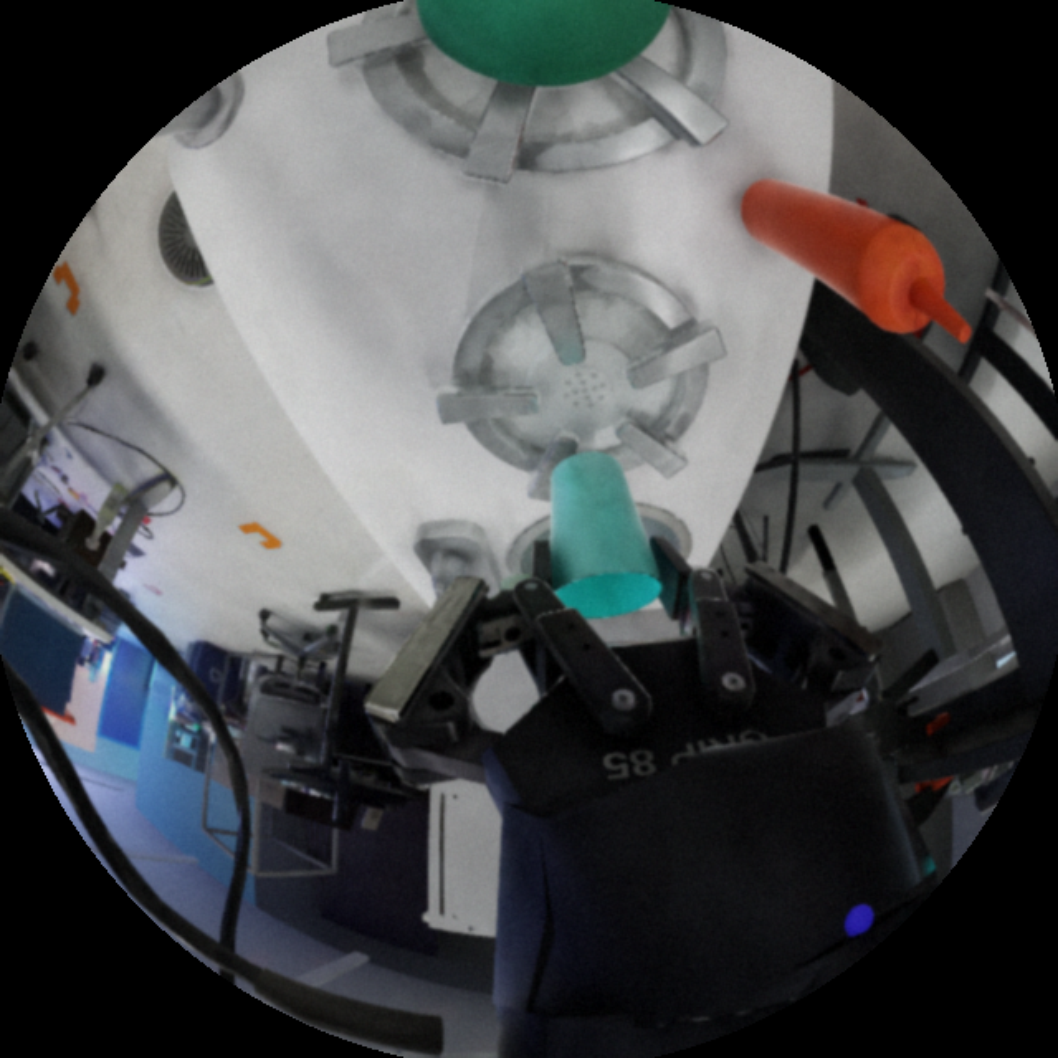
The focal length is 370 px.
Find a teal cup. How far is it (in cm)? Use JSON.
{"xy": [595, 503], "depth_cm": 15.3}
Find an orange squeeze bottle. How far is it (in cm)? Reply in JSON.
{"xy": [771, 219], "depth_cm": 8.3}
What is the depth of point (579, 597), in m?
0.17
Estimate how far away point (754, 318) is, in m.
0.14
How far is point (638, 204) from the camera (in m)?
0.11
